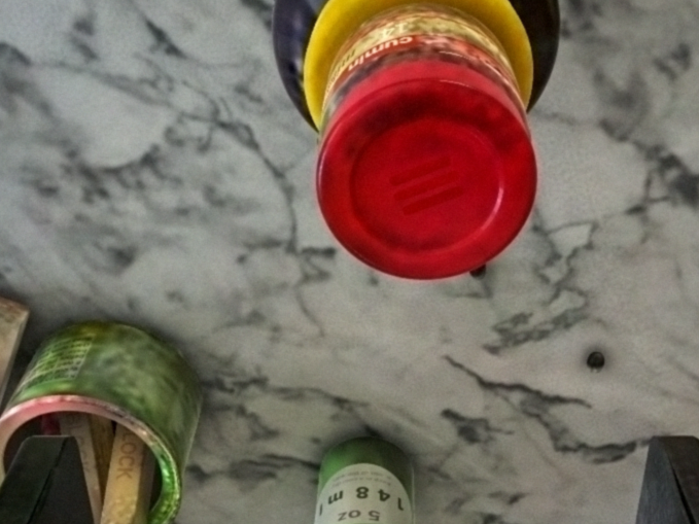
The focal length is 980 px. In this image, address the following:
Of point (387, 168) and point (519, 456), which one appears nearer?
point (387, 168)

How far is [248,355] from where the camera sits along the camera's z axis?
477mm

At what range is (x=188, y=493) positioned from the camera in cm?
52.3

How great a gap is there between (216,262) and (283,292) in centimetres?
3.4

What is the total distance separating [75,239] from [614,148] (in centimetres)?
24.2

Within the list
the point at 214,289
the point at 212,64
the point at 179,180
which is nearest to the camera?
the point at 212,64

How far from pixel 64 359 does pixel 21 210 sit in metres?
0.069

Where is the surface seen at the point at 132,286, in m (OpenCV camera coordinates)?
(-0.101, 0.011, 0.460)

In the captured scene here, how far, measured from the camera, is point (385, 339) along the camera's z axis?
0.469 metres

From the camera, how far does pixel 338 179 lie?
19.2 cm

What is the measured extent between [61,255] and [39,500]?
0.337m

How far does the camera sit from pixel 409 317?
0.462m

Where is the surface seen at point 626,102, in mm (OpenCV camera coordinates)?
(115, -66, 404)

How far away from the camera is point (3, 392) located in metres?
0.489

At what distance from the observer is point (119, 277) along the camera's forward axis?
1.500 feet

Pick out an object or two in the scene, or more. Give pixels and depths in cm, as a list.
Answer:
- open green can (110, 379): 43.4 cm

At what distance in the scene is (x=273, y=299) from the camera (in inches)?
18.10

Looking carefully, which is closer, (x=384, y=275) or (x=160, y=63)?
(x=160, y=63)
